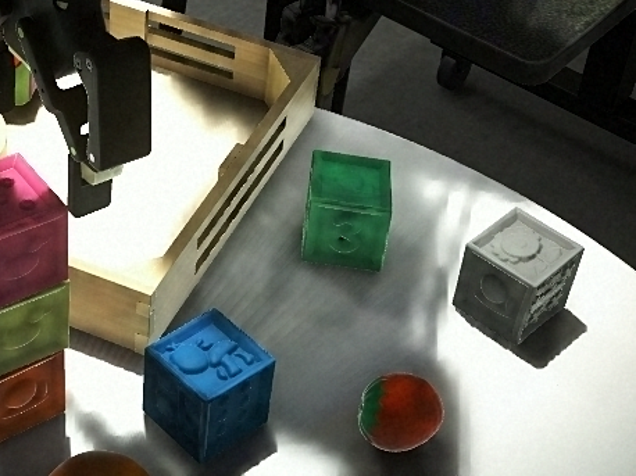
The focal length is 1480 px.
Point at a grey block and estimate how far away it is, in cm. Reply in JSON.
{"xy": [496, 275], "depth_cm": 91.2}
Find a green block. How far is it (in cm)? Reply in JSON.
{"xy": [364, 215], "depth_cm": 94.3}
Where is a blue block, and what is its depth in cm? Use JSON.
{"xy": [222, 368], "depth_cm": 82.7}
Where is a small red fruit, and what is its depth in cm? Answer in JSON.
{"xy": [392, 398], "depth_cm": 82.9}
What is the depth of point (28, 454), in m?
0.837
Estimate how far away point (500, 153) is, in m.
2.283
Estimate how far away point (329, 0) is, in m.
1.186
